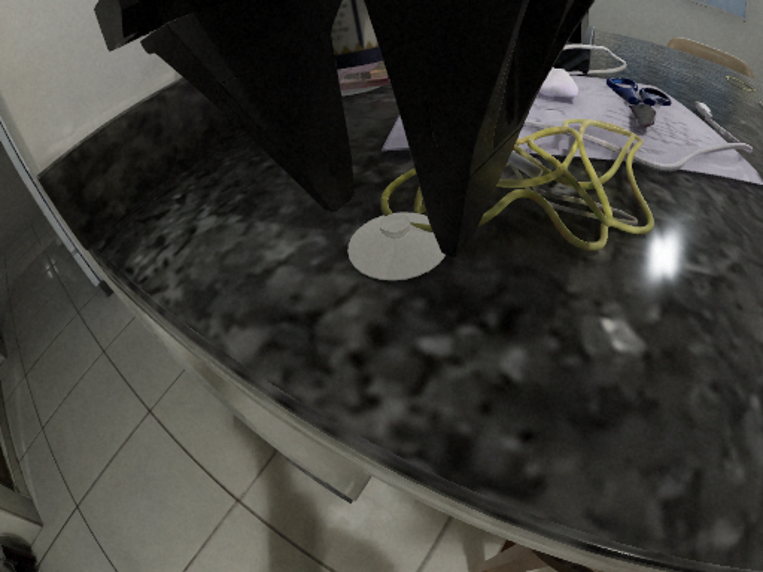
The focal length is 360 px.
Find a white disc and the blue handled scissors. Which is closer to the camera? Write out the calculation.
White disc: pixel (382, 248), depth: about 10.6 cm
Blue handled scissors: pixel (644, 118), depth: about 14.2 cm
Compare the depths: 10.6 < 14.2
Closer to the camera: white disc
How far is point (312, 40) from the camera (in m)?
0.08
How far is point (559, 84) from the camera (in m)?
0.17
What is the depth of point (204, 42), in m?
0.06
